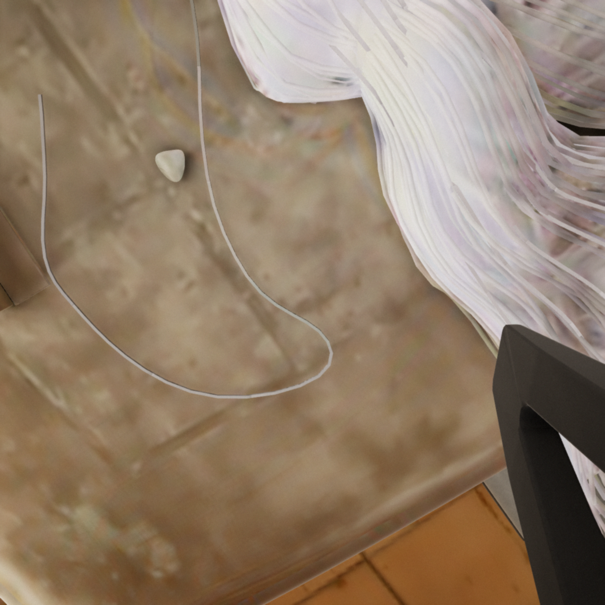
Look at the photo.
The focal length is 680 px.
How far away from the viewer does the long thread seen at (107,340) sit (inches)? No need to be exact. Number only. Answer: 9
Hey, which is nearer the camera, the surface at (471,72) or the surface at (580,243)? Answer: surface at (471,72)
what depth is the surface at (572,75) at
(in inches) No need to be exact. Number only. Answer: 8
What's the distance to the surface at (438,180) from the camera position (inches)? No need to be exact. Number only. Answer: 7
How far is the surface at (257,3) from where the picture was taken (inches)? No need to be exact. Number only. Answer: 7
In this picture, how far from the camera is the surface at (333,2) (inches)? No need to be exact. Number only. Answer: 7
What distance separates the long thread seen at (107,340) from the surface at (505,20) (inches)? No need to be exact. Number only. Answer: 6
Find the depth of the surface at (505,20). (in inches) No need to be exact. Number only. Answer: 7
